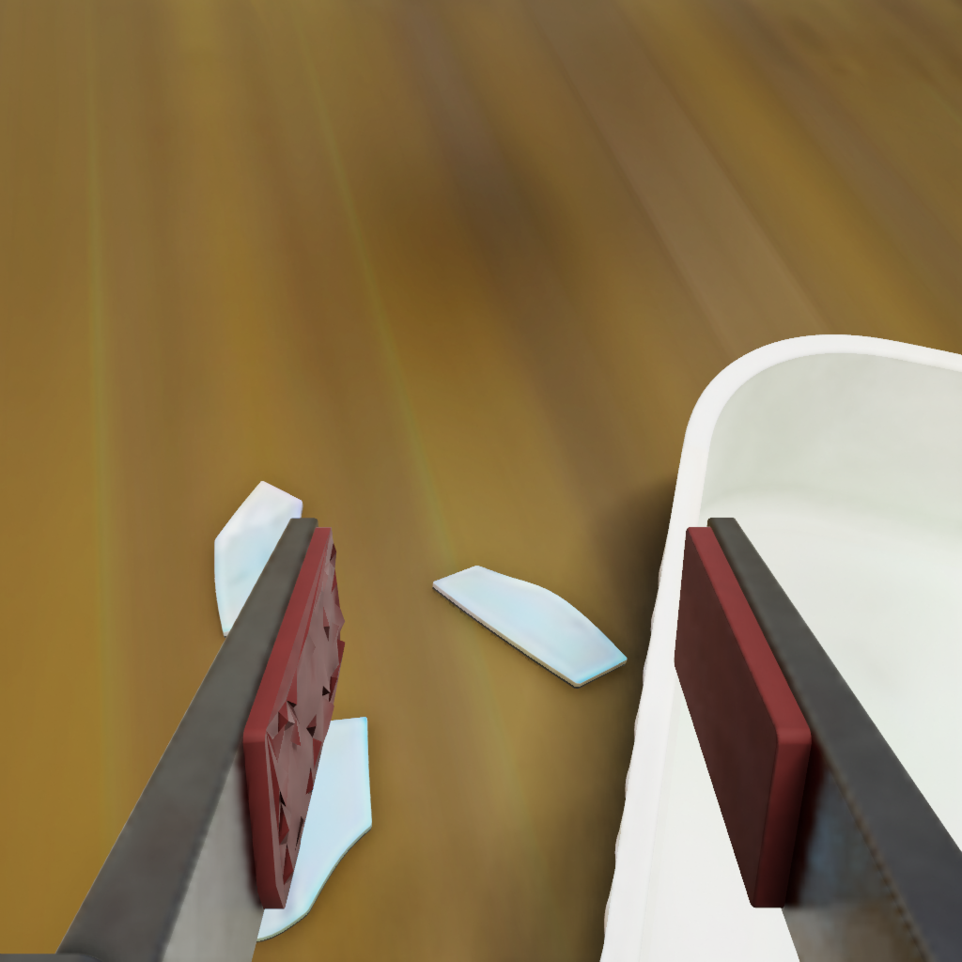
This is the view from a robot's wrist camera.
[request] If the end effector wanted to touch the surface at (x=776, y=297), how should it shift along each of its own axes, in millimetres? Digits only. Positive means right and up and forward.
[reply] (110, -19, 259)
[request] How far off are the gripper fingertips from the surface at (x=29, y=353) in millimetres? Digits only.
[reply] 250
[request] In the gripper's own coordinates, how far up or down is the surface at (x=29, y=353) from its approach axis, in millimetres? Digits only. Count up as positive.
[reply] -23
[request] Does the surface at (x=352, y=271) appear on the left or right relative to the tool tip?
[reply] left
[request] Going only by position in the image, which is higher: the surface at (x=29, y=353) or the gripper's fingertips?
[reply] the surface at (x=29, y=353)
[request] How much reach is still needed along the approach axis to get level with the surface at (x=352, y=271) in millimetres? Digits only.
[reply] 249
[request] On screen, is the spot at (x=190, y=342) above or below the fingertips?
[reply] above
